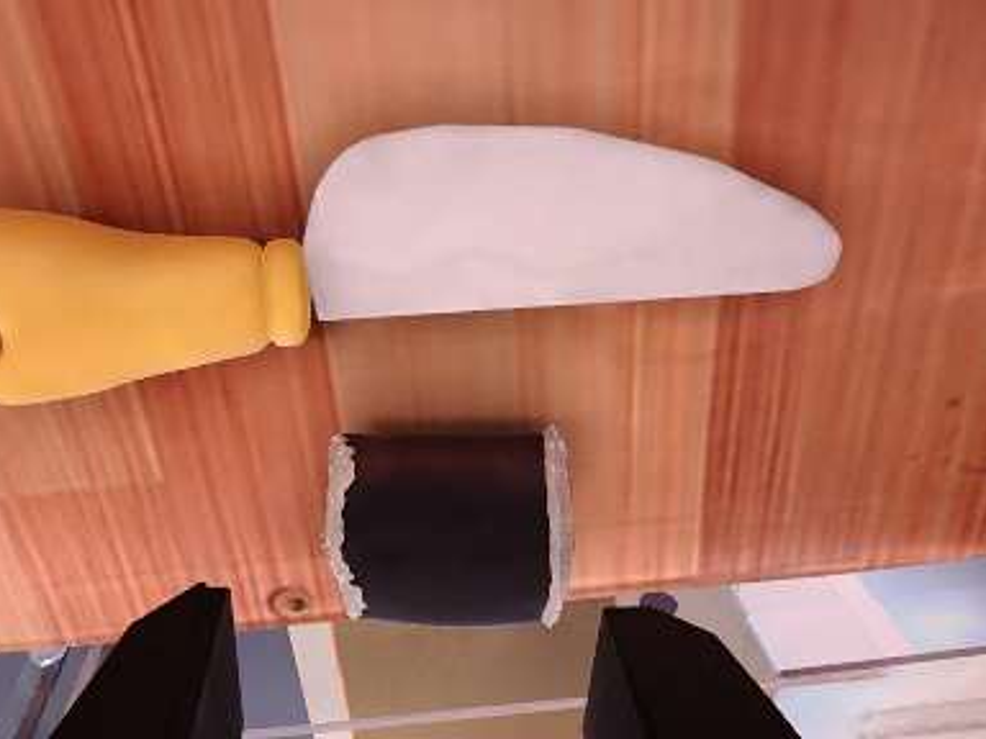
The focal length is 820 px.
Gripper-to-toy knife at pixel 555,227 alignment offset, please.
Right 19 millimeters and up 42 millimeters
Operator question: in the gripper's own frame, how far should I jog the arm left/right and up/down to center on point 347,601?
Left 10 millimeters and down 12 millimeters
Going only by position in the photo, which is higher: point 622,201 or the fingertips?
Point 622,201
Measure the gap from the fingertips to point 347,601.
~28 millimeters
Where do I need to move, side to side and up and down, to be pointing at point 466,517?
Right 7 millimeters and up 8 millimeters
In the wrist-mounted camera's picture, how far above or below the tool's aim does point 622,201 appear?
Up 45 millimeters
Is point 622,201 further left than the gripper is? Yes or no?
No
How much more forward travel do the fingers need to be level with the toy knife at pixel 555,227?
~39 millimeters
